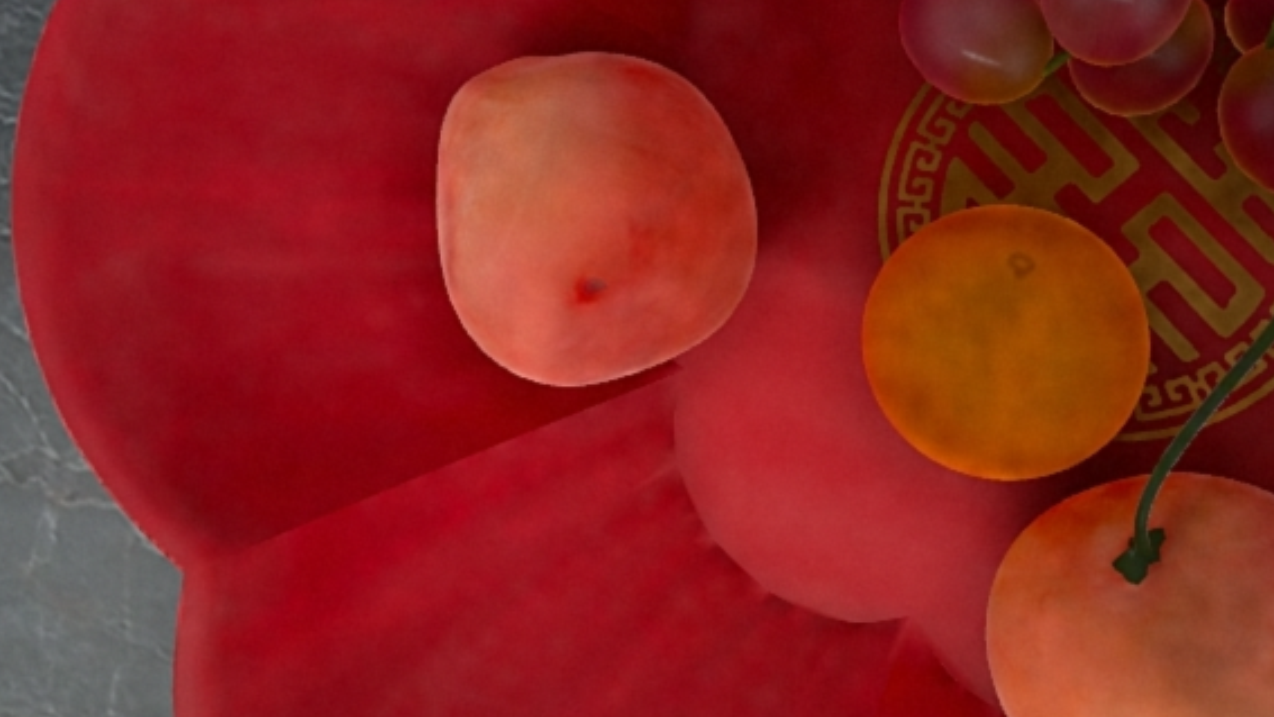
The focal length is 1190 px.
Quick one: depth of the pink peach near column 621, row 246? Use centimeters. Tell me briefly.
It's about 13.4 centimetres away.

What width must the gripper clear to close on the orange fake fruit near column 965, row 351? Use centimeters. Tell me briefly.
Somewhere near 3.2 centimetres.

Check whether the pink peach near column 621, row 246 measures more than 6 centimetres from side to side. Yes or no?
no

